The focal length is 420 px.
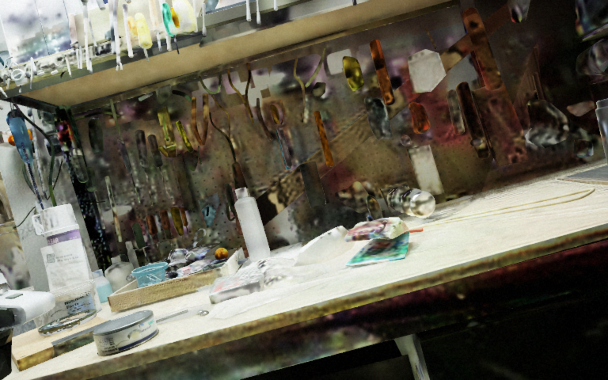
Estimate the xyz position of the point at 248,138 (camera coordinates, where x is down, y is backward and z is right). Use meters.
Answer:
(-0.142, -1.159, -0.153)

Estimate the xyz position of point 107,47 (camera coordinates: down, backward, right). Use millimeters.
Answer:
(-301, -886, -417)

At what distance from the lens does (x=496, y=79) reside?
107.4 cm

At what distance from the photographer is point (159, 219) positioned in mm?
1168

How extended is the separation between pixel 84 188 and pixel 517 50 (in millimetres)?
1244

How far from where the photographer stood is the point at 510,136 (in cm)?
111.0

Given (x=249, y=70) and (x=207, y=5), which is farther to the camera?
(x=249, y=70)

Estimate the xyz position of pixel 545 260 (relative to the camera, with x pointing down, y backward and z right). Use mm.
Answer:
(94, -560, 323)

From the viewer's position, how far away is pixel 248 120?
1158 millimetres

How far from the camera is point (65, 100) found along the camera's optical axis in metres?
1.111

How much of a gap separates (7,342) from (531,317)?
0.659m

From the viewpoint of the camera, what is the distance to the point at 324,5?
0.896 meters

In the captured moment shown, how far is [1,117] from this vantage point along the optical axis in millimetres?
1211

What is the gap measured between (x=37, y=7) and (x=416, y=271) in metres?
1.048

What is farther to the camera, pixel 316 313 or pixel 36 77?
pixel 36 77

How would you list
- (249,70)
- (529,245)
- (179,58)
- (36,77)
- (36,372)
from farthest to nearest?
(249,70) > (179,58) > (36,77) > (36,372) > (529,245)

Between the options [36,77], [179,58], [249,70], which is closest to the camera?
[36,77]

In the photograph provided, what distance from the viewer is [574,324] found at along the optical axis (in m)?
0.556

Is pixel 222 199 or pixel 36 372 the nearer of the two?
pixel 36 372

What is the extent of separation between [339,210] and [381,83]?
1.169ft

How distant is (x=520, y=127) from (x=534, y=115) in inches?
1.67

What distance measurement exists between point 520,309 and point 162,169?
936mm

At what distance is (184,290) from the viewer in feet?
2.861
